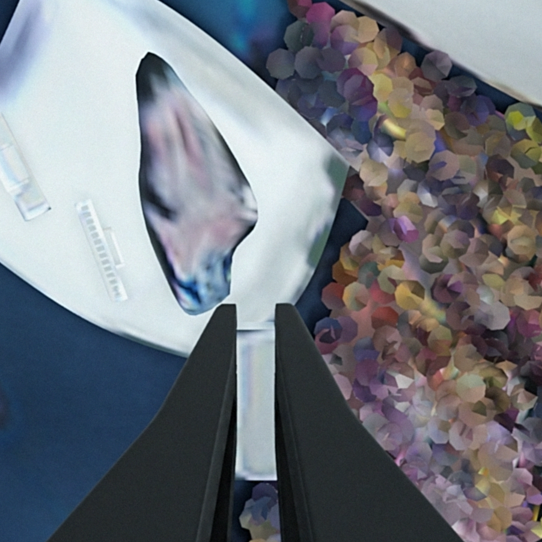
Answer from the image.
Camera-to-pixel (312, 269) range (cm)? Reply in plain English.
17.4 centimetres from the camera.
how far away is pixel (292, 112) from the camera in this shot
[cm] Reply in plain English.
Pixel (292, 112) sits about 16.6 centimetres away.
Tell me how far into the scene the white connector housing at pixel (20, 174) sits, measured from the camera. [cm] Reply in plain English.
Somewhere near 16.0 centimetres.
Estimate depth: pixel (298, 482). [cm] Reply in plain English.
About 6.4 centimetres from the camera.
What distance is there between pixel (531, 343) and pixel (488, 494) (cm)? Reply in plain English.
Looks like 4.8 centimetres.
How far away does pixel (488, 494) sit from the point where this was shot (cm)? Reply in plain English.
It's about 18.1 centimetres away.
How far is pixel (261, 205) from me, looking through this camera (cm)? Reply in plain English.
I'd say 16.5 centimetres.
